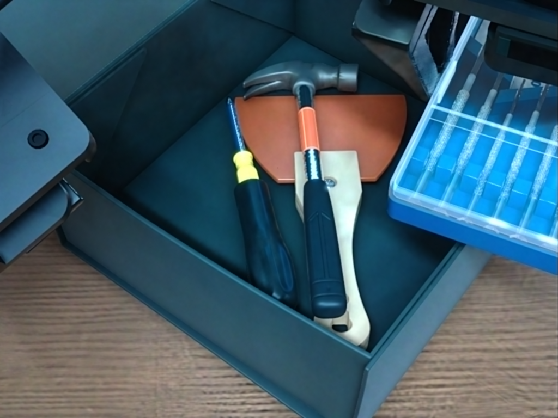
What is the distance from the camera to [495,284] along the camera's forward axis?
425 millimetres

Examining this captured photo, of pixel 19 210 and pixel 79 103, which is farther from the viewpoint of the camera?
pixel 79 103

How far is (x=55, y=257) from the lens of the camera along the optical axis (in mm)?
434

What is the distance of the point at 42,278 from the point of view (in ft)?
1.40

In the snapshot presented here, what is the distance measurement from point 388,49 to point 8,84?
0.13 m

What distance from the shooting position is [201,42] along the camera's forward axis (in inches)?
17.72

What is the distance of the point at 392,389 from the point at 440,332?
0.04 meters

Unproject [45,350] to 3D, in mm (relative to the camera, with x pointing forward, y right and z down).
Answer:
(403, -110, 67)

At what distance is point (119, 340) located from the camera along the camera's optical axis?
0.41 m

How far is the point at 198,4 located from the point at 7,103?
0.745ft

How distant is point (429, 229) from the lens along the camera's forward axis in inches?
12.41

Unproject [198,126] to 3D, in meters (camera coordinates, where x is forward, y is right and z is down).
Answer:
(0.482, -0.046, -0.046)

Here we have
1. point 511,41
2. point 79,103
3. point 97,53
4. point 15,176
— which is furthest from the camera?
point 97,53

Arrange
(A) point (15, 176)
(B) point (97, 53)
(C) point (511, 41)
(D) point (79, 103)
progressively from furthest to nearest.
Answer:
(B) point (97, 53), (D) point (79, 103), (C) point (511, 41), (A) point (15, 176)

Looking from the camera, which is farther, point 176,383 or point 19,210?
point 176,383

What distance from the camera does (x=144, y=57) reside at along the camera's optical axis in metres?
0.41

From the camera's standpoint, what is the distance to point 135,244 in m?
0.37

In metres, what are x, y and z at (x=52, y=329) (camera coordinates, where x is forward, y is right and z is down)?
(0.410, -0.108, 0.057)

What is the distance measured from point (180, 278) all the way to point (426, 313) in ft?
0.34

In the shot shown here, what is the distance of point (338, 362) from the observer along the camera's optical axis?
0.33 m

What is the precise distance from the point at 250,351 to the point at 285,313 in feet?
0.20

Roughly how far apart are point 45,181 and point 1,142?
0.01 meters

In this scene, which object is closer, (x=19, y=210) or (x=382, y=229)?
(x=19, y=210)
